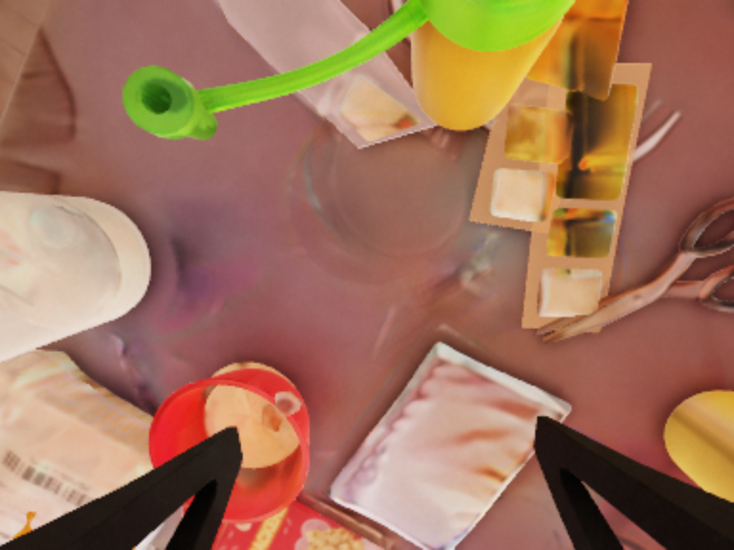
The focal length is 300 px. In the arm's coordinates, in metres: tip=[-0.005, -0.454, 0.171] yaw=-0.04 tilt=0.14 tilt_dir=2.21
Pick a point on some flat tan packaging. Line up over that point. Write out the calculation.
Flat tan packaging: at (589, 209)
Spot straight below the gripper: (400, 325)
Offset right in the image ≈ 0.122 m
Offset up in the image ≈ 0.077 m
Image right, in the arm's axes = (cos(yaw), sin(yaw)) = (cos(-0.04), sin(-0.04)) = (0.999, -0.040)
Image up, in the arm's axes = (-sin(yaw), cos(yaw)) = (0.040, 0.999)
Move = offset right × image right + offset up × image up = 0.122 × (0.999, -0.040) + 0.077 × (0.040, 0.999) = (0.125, 0.072) m
Goal = tip + move = (-0.005, -0.454) + (0.125, 0.072) = (0.120, -0.382) m
Length of the move = √(0.125² + 0.072²) = 0.144 m
Lined up to begin with (within 0.02 m)? 0.144 ≥ 0.02, so no
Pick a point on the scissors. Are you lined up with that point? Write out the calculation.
Scissors: at (626, 298)
Spot straight below the gripper: (400, 325)
Offset right in the image ≈ 0.148 m
Offset up in the image ≈ 0.019 m
Image right, in the arm's axes = (cos(yaw), sin(yaw)) = (cos(-0.04), sin(-0.04)) = (0.999, -0.040)
Image up, in the arm's axes = (-sin(yaw), cos(yaw)) = (0.040, 0.999)
Move = offset right × image right + offset up × image up = 0.148 × (0.999, -0.040) + 0.019 × (0.040, 0.999) = (0.149, 0.013) m
Goal = tip + move = (-0.005, -0.454) + (0.149, 0.013) = (0.144, -0.441) m
Length of the move = √(0.149² + 0.013²) = 0.150 m
Lined up (within 0.02 m)? 0.150 ≥ 0.02, so no
